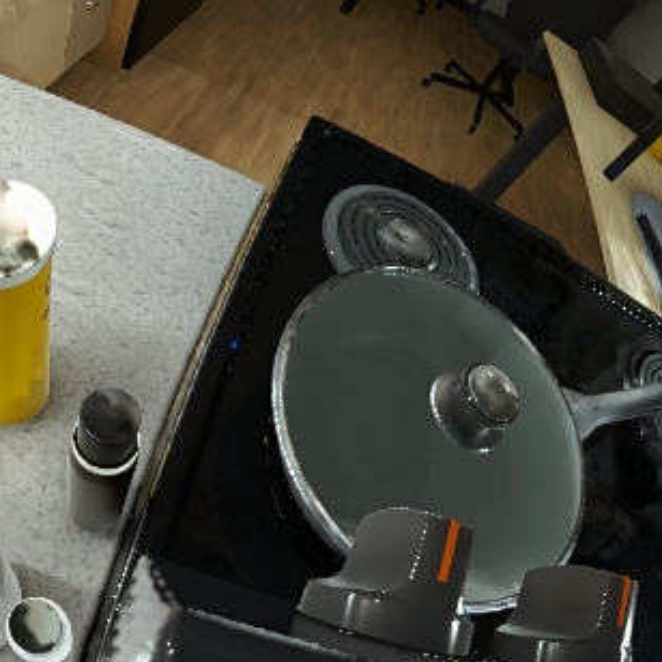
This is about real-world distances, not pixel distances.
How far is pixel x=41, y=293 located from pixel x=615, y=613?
12.3 inches

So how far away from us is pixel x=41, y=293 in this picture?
11.8 inches

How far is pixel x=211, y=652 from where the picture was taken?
2.9 inches

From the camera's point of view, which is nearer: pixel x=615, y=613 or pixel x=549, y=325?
pixel x=615, y=613

